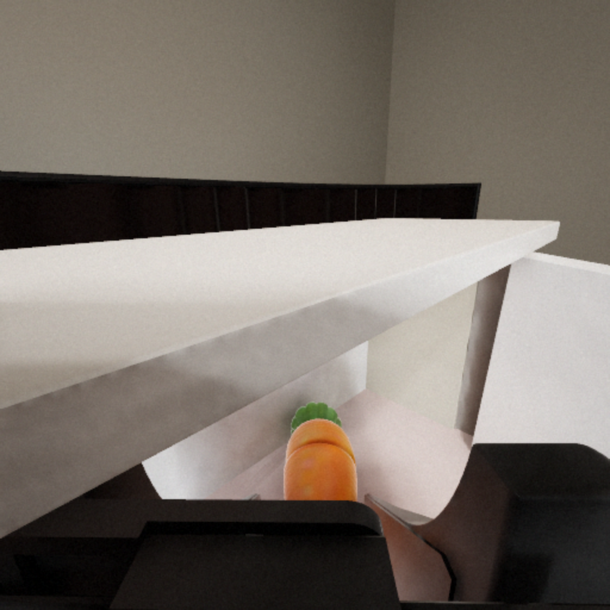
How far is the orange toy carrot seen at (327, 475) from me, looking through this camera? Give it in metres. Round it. 0.13 m.
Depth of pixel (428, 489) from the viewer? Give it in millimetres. Close to 166 mm.
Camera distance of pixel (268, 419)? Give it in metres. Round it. Close to 0.18 m.
